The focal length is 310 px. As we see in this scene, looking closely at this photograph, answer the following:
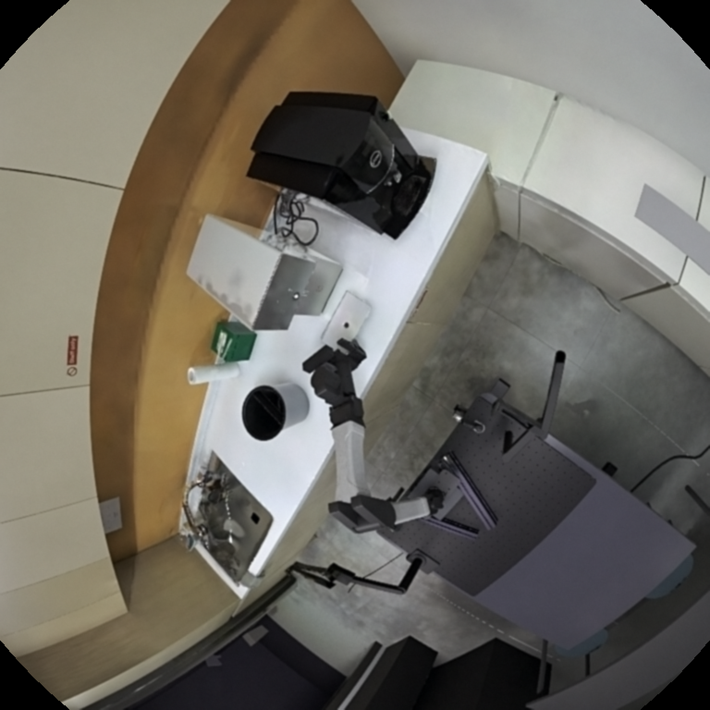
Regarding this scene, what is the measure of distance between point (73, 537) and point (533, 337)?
2.100 metres

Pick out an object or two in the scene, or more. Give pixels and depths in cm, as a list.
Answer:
- black coffee machine (348,136): 54.1 cm
- grey bin (295,404): 98.2 cm
- white paper roll (200,374): 104.2 cm
- green tissue box (236,349): 109.3 cm
- water dispenser (267,299): 62.7 cm

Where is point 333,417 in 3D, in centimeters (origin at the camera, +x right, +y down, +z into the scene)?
(-5.3, 15.1, 74.8)

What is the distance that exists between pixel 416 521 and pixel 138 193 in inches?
52.84

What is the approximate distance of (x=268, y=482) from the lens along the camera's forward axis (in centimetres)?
119.1

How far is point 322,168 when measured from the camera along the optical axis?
1.967ft

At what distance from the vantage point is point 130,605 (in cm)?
103.0

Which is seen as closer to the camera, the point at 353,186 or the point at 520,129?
the point at 353,186

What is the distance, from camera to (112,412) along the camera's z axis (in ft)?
2.942

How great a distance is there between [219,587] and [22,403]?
1.767m

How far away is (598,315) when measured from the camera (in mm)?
1248

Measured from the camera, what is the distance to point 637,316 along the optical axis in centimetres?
113.6

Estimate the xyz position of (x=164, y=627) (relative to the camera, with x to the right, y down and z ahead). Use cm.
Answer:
(-106.1, 151.3, 103.6)

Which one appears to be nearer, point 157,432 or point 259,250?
point 259,250

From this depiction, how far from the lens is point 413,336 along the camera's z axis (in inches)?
44.14

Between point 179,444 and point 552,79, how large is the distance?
2.135m

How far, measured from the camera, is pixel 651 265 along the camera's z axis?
62.1 centimetres

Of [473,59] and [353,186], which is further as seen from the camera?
[473,59]
